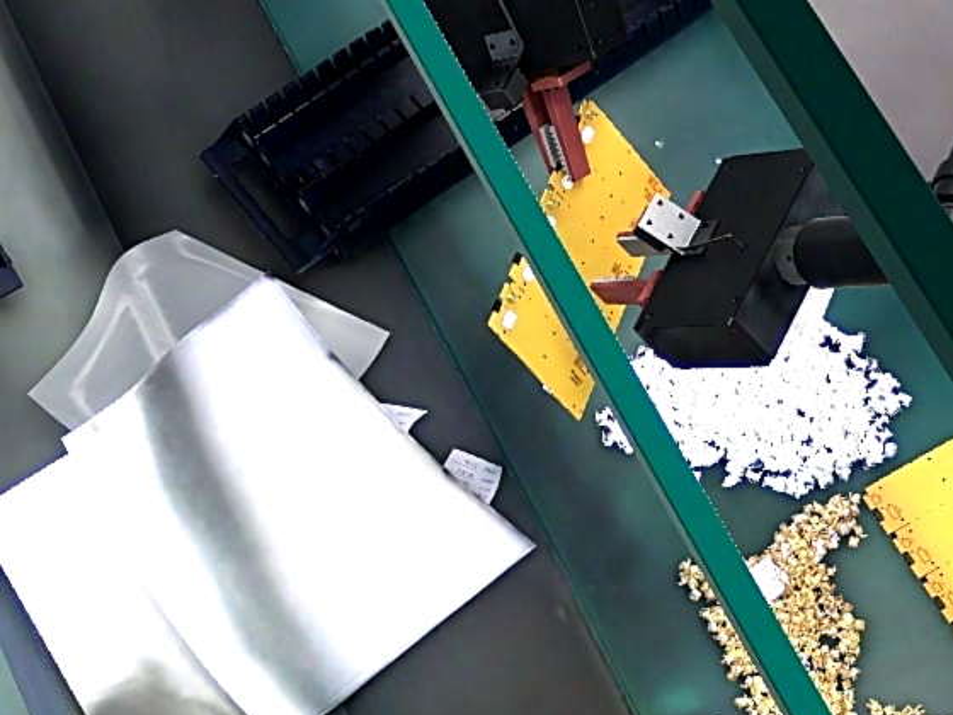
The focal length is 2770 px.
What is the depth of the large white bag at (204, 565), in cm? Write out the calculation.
Real size ≈ 30.5 cm
Opposite edges: (65, 678), (391, 416)
Apparent size = √((391 − 65)² + (678 − 416)²) = 418 px
Depth = focal length × real size ÷ apparent size = 2770 × 30.5 ÷ 418 = 202.1 cm
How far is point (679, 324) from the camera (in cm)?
171.2
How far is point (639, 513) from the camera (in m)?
2.020
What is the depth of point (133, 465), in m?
2.037
